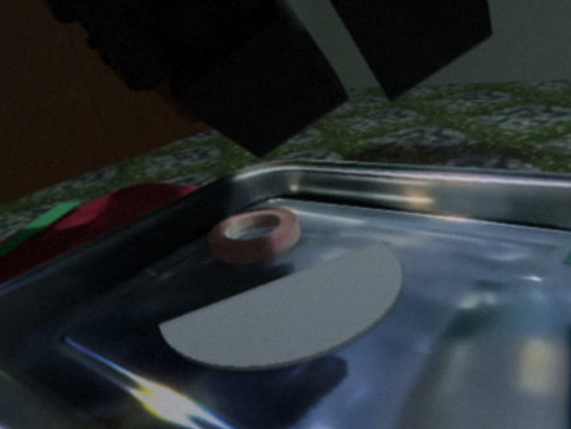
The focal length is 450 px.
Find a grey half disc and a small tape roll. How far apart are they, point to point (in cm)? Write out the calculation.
Grey half disc: pixel (274, 318), depth ≈ 16.6 cm
Small tape roll: pixel (239, 252), depth ≈ 20.8 cm
Gap in the image plane ≈ 3.1 cm
Depth gap = 20.8 − 16.6 = 4.2 cm
Distance = √(gap in the image plane² + depth gap²) = √(3.1² + 4.2²) = 5.2 cm
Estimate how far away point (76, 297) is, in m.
0.205
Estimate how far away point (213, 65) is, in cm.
7.5
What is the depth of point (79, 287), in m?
0.207
